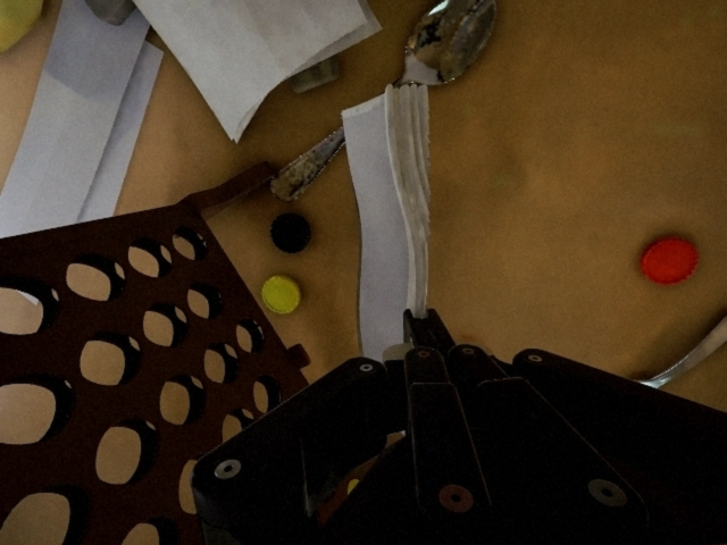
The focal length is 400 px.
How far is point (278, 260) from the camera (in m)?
0.324
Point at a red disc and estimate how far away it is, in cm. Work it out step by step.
Pixel: (661, 257)
Edges: (669, 237), (669, 284)
Apparent span = 284 - 237 = 47 px
Actual span ~ 3.3 cm
Depth = focal length * actual span / apparent span = 400 * 3.3 / 47 = 28.1 cm
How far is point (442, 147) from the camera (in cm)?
27.6
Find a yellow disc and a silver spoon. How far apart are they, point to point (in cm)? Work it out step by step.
Yellow disc: at (280, 300), depth ~ 32.9 cm
Silver spoon: at (443, 28), depth ~ 25.2 cm
Offset in the image plane ~ 21.2 cm
Depth offset = 32.9 - 25.2 = 7.7 cm
Distance = sqrt(offset in the image plane**2 + depth offset**2) = sqrt(21.2**2 + 7.7**2) = 22.6 cm
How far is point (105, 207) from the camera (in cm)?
34.0
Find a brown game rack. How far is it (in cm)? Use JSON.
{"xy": [92, 525], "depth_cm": 14.0}
